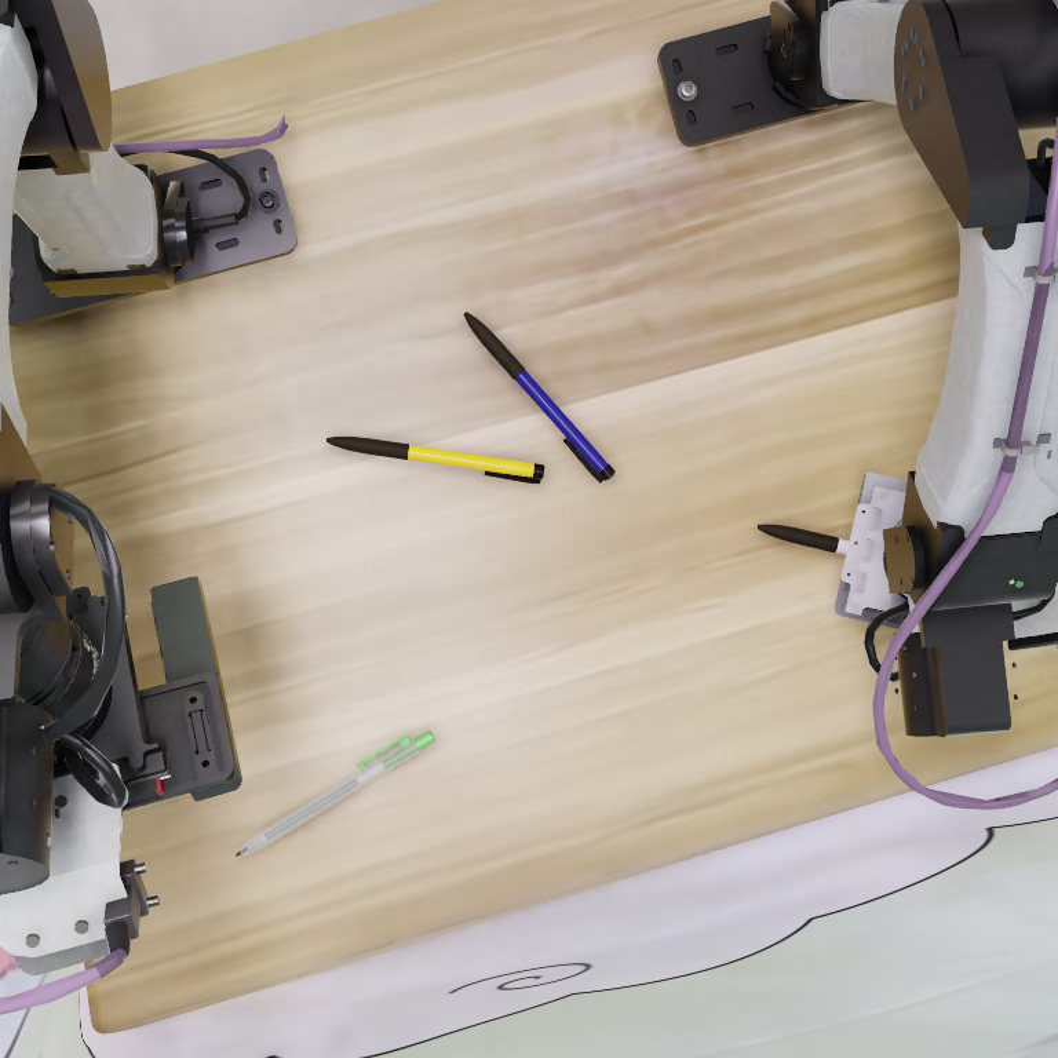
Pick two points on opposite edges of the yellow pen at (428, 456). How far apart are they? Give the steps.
Real size ≈ 14.6 cm
Edges: (326, 441), (544, 475)
Size in the image = √((544 − 326)² + (475 − 441)²) = 221 px
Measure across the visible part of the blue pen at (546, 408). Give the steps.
Real size ≈ 14.6 cm
Edges: (464, 314), (608, 479)
Size in the image = √((608 − 464)² + (479 − 314)²) = 219 px
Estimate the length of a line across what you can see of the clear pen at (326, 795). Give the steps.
Real size ≈ 14.7 cm
Edges: (239, 849), (430, 732)
Size in the image = √((430 − 239)² + (849 − 732)²) = 224 px
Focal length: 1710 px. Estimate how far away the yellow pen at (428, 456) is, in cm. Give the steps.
Depth = focal length × real size ÷ size in the image = 1710 × 14.6 ÷ 221 = 113.0 cm
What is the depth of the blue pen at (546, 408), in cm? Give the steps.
Depth = focal length × real size ÷ size in the image = 1710 × 14.6 ÷ 219 = 114.0 cm
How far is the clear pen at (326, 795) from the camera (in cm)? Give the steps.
Depth = focal length × real size ÷ size in the image = 1710 × 14.7 ÷ 224 = 112.2 cm
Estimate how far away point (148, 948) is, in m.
1.131
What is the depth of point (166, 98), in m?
1.132
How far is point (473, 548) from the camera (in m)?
1.144
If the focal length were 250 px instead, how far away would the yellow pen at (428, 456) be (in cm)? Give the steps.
Depth = focal length × real size ÷ size in the image = 250 × 14.6 ÷ 221 = 16.5 cm
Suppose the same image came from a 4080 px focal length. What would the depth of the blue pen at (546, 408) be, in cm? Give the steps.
Depth = focal length × real size ÷ size in the image = 4080 × 14.6 ÷ 219 = 272.0 cm
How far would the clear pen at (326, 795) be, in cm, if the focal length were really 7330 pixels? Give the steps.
Depth = focal length × real size ÷ size in the image = 7330 × 14.7 ÷ 224 = 481.0 cm
